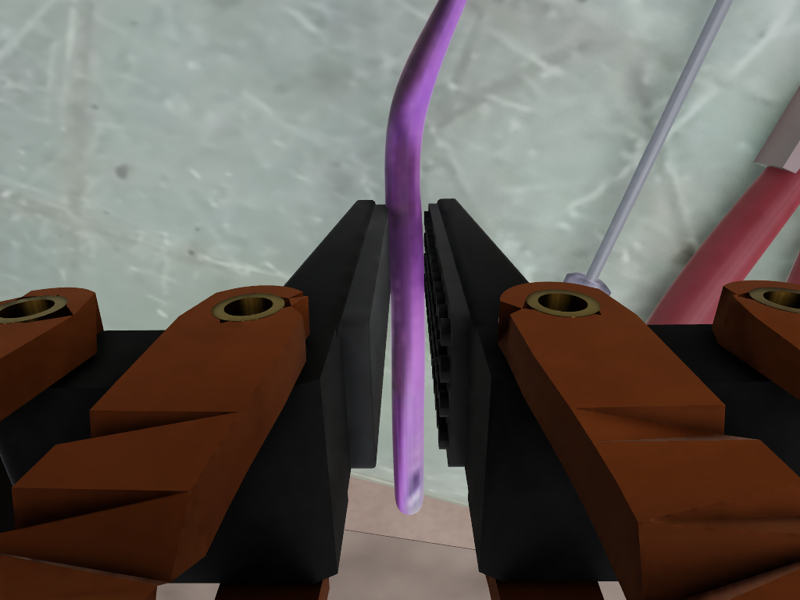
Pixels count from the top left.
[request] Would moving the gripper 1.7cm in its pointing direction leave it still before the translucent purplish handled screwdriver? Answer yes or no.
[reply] yes
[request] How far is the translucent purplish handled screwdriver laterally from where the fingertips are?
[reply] right 6.5cm
